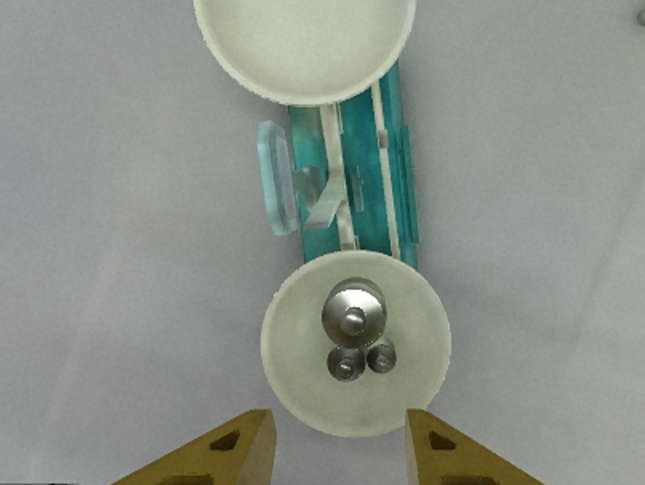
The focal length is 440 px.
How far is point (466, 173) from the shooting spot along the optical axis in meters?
0.237

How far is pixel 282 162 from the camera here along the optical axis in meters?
0.110

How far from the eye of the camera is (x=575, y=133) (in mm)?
228

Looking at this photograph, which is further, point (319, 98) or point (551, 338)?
point (551, 338)

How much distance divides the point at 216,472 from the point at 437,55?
221 millimetres

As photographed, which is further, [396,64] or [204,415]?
[204,415]

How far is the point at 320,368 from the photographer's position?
17.8 cm

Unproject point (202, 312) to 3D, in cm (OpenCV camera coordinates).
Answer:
(-6.5, 3.9, 26.0)

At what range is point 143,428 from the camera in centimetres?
27.0

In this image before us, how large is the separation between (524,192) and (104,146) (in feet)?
0.760

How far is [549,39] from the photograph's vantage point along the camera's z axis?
0.741 feet

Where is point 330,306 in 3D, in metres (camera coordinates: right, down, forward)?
(0.004, 0.022, 0.155)

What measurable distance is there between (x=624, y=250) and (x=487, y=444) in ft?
0.443

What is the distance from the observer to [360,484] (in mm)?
258

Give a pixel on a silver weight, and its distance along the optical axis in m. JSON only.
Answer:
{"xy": [354, 324], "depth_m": 0.146}

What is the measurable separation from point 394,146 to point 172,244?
0.134 meters

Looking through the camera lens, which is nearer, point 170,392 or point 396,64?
point 396,64

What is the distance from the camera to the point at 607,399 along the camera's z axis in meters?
0.237
